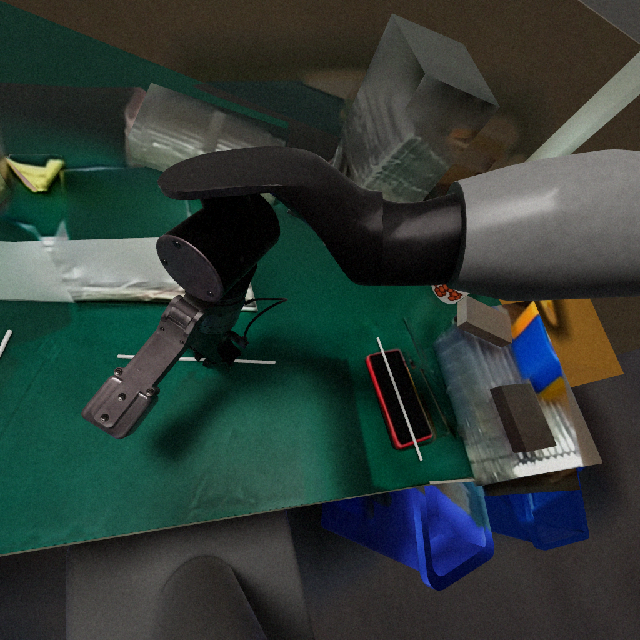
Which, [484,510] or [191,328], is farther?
[484,510]

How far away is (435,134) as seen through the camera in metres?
0.574

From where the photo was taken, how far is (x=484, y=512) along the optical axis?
2.155 ft

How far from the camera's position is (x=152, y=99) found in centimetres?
59.8

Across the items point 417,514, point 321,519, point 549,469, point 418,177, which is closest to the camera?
point 549,469

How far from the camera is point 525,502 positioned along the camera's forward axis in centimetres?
110.2

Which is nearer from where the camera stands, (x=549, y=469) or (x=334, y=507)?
(x=549, y=469)

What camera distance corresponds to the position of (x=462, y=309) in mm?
570

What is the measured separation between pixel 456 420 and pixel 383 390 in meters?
0.157

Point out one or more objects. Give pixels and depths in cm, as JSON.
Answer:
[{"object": "yellow note", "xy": [34, 167], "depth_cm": 49.0}, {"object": "red phone", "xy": [387, 406], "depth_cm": 53.0}, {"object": "dark grey block", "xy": [520, 413], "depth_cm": 49.2}]

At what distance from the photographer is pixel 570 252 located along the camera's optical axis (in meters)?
0.171

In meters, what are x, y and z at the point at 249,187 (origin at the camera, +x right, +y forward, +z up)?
(-0.040, 0.176, 0.075)

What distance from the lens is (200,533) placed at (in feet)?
2.441

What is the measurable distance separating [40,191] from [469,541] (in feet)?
3.358

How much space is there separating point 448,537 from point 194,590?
0.534m

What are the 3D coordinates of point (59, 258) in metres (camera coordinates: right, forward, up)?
(-0.378, 0.451, 0.089)

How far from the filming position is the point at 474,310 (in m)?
0.563

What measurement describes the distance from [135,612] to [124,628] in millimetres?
28
